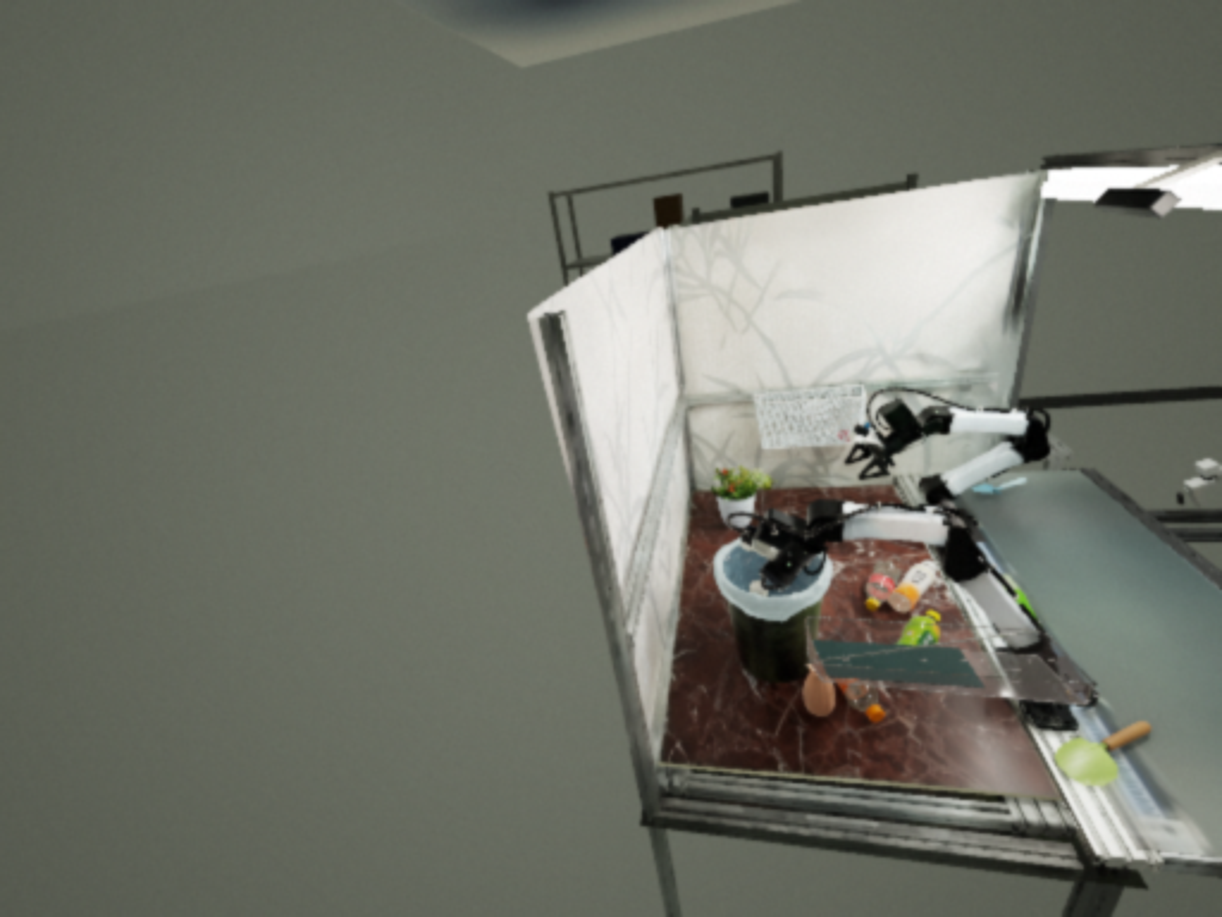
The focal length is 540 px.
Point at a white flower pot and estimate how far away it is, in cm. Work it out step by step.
Pixel: (741, 497)
Edges: (716, 469), (754, 507)
Size in pixels = sqrt((754 - 716)**2 + (507 - 469)**2) = 54 px
Actual size ~ 17.3 cm
Distance from the camera = focal length * actual size / size in pixels = 540 * 17.3 / 54 = 173.0 cm
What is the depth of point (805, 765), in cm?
105.5
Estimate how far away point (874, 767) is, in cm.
103.1
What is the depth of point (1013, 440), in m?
1.498
